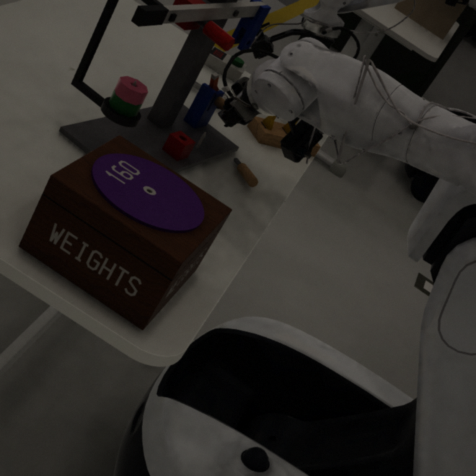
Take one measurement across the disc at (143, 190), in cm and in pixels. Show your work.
Physical span ≈ 13.9 cm
Edge pixels: (93, 165), (202, 220)
Apparent span = √((202 − 93)² + (220 − 165)²) = 122 px
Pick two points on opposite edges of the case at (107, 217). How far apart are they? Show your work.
Physical span ≈ 20.4 cm
Edge pixels: (49, 178), (192, 273)
Apparent span = √((192 − 49)² + (273 − 178)²) = 172 px
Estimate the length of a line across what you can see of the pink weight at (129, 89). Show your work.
Physical span ≈ 4.3 cm
Edge pixels: (117, 83), (145, 97)
Apparent span = √((145 − 117)² + (97 − 83)²) = 31 px
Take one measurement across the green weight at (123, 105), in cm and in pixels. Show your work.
Physical span ≈ 4.3 cm
Edge pixels: (110, 98), (138, 113)
Apparent span = √((138 − 110)² + (113 − 98)²) = 32 px
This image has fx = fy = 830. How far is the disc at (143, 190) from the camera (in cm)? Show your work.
Depth = focal length × physical span ÷ apparent span = 830 × 13.9 ÷ 122 = 94.6 cm
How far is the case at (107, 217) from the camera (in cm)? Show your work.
Depth = focal length × physical span ÷ apparent span = 830 × 20.4 ÷ 172 = 98.4 cm
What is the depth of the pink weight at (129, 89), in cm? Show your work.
Depth = focal length × physical span ÷ apparent span = 830 × 4.3 ÷ 31 = 115.1 cm
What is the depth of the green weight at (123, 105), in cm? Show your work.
Depth = focal length × physical span ÷ apparent span = 830 × 4.3 ÷ 32 = 111.5 cm
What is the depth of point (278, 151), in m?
1.527
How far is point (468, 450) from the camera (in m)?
1.308
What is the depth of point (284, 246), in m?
2.745
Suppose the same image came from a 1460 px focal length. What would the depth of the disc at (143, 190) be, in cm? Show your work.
Depth = focal length × physical span ÷ apparent span = 1460 × 13.9 ÷ 122 = 166.3 cm
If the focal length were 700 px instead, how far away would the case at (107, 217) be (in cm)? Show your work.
Depth = focal length × physical span ÷ apparent span = 700 × 20.4 ÷ 172 = 83.0 cm
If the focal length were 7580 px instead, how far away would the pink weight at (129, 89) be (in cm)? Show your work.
Depth = focal length × physical span ÷ apparent span = 7580 × 4.3 ÷ 31 = 1051.4 cm
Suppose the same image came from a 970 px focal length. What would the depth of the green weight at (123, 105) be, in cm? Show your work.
Depth = focal length × physical span ÷ apparent span = 970 × 4.3 ÷ 32 = 130.3 cm
